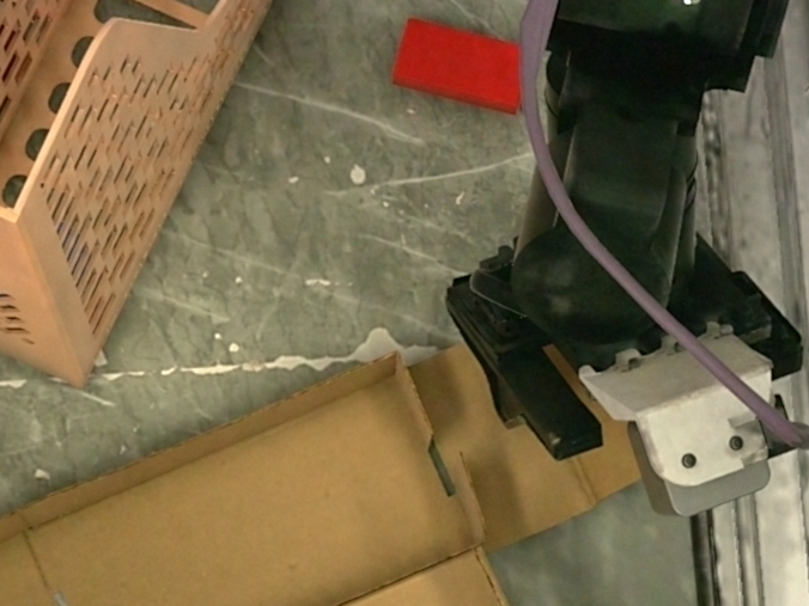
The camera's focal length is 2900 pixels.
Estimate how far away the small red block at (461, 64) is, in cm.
128.4
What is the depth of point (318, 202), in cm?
129.9
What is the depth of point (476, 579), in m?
1.210
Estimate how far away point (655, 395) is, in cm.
109.2
